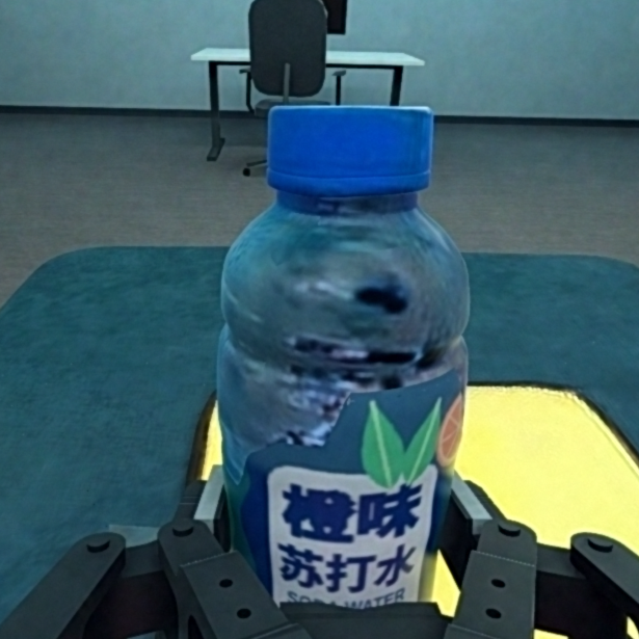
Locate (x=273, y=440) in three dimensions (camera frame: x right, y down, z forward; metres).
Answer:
(-0.011, 0.027, 0.122)

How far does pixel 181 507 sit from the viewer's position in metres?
0.149

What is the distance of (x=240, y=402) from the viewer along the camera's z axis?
0.413 feet

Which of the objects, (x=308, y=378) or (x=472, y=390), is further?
(x=472, y=390)

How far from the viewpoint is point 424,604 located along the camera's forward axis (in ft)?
0.356

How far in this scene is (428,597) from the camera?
0.520 feet

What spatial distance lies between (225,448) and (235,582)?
0.044 m

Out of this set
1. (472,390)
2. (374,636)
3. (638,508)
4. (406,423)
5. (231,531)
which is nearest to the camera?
(374,636)

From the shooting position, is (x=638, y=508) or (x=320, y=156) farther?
(x=638, y=508)

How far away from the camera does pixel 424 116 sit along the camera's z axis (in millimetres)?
112

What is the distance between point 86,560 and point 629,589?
11.2 centimetres

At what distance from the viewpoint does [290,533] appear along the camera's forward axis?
131 millimetres

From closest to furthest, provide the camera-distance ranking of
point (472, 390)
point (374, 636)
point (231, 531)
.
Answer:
point (374, 636) → point (231, 531) → point (472, 390)

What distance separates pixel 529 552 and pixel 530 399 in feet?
1.013

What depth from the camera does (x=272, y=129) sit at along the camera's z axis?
0.116m

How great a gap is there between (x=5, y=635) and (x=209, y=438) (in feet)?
0.866

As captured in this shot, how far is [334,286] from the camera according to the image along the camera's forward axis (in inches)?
4.25

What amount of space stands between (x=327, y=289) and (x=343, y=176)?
0.081 ft

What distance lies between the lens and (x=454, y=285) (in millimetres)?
119

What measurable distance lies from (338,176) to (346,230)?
12 mm

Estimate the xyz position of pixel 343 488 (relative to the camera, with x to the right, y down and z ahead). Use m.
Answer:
(0.005, 0.038, 0.122)

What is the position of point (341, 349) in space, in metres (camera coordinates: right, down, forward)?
(0.004, 0.006, 0.110)

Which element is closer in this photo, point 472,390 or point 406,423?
point 406,423
